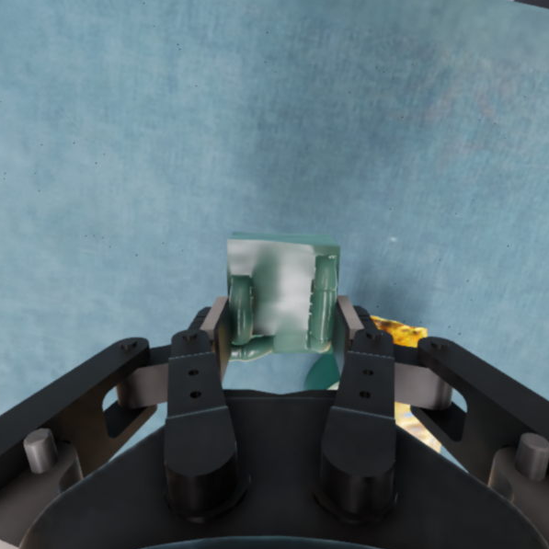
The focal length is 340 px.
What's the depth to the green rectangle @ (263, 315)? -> Roughly 6.1 in
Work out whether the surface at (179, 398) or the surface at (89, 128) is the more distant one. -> The surface at (89, 128)
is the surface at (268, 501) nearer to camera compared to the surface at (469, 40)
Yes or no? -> Yes
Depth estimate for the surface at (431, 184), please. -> Roughly 9.8 in
